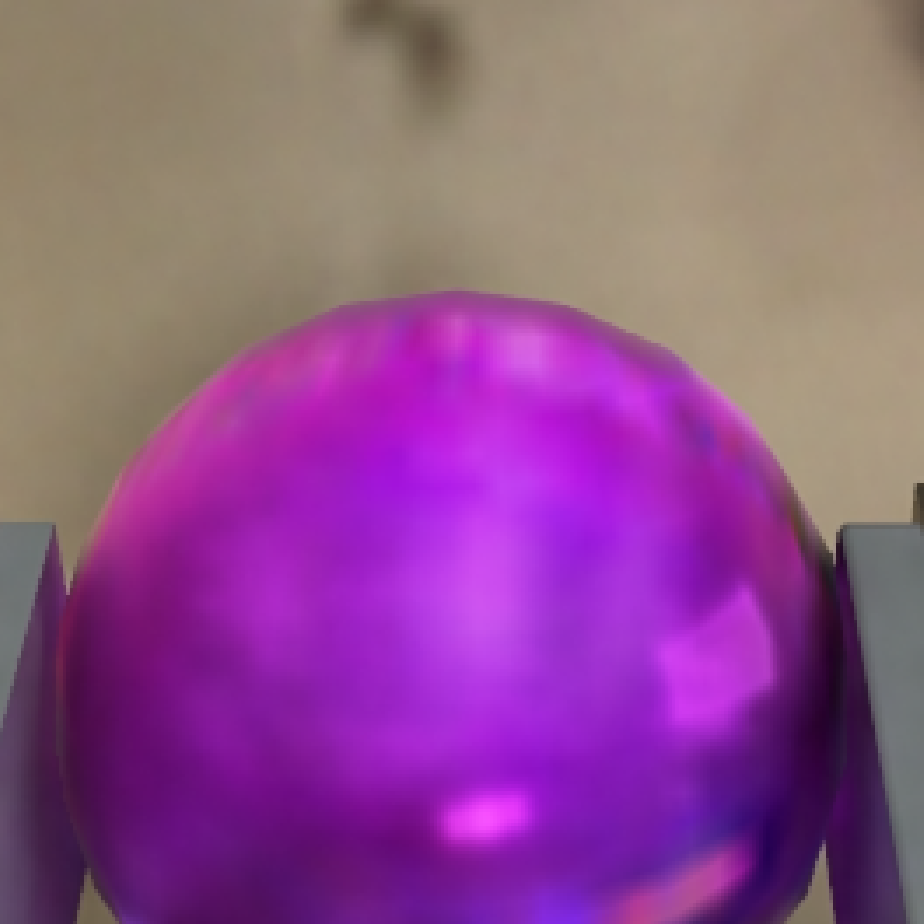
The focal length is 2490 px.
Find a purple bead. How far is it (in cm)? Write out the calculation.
Location: (519, 537)
Opposite edges: (56, 698), (847, 698)
Span in the image = 847 - 56 = 791 px
Physical span ≈ 2.8 cm
Distance = focal length × physical span / span in the image = 2490 × 2.8 / 791 = 8.8 cm
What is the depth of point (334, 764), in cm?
8.0
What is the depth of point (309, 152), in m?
0.225
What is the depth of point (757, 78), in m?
0.227
